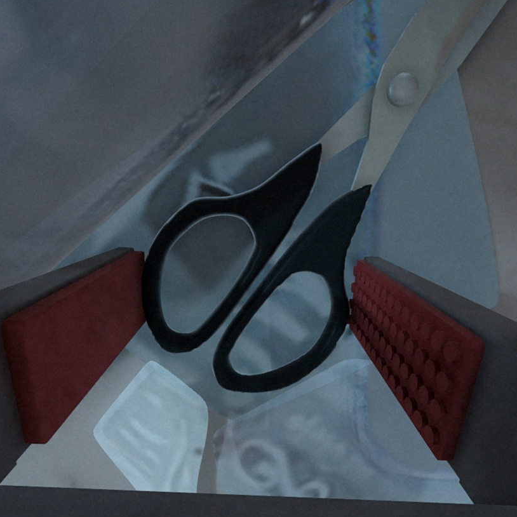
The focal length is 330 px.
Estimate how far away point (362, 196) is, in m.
0.090
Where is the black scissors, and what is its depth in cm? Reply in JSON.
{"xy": [422, 47], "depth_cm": 8.3}
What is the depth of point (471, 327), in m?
0.050
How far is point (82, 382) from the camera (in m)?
0.065
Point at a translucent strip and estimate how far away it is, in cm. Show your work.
Location: (153, 449)
Edges: (115, 400), (199, 468)
Size in pixels = sqrt((199 - 115)^2 + (468 - 400)^2) = 108 px
True size ≈ 3.7 cm
Distance from the camera = focal length * true size / size in pixels = 330 * 3.7 / 108 = 11.3 cm
